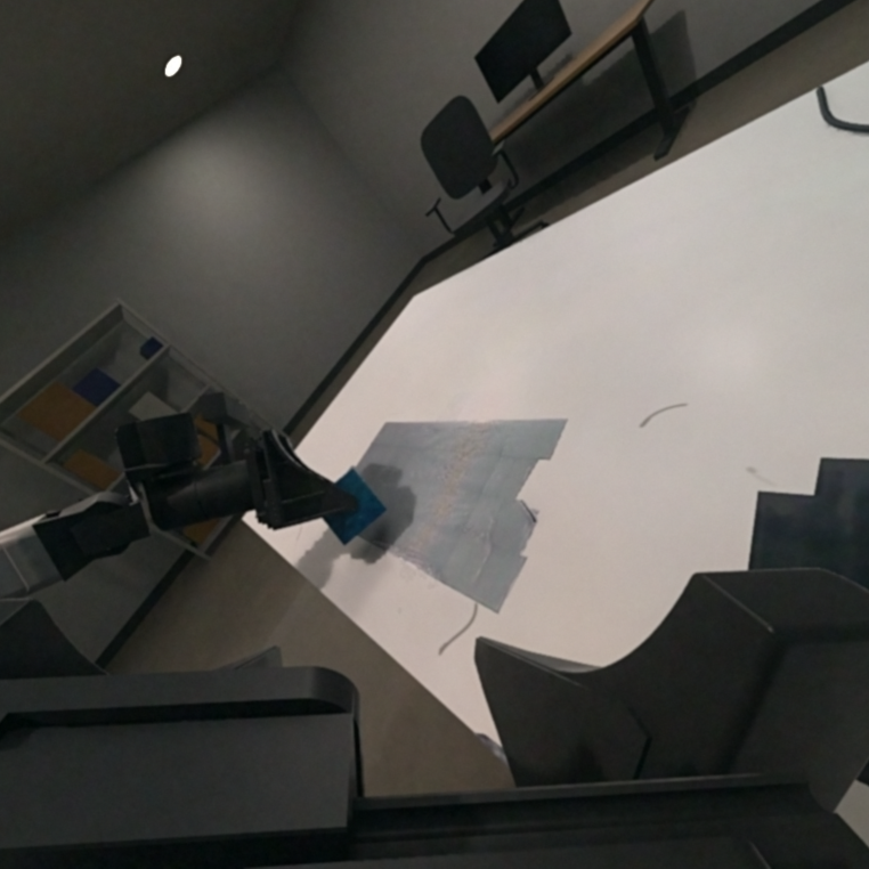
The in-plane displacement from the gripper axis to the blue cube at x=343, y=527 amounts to 0.034m left and 0.094m down.
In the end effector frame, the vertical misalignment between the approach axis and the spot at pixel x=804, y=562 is 0.006m up.
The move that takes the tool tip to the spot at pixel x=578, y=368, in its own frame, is 0.217m right, 0.063m up and 0.271m forward.
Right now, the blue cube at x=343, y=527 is 0.245m from the gripper tips.
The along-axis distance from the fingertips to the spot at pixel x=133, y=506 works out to 0.203m.
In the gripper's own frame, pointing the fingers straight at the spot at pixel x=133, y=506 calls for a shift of 0.226m left and 0.051m down.
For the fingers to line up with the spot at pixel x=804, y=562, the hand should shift 0.212m right.
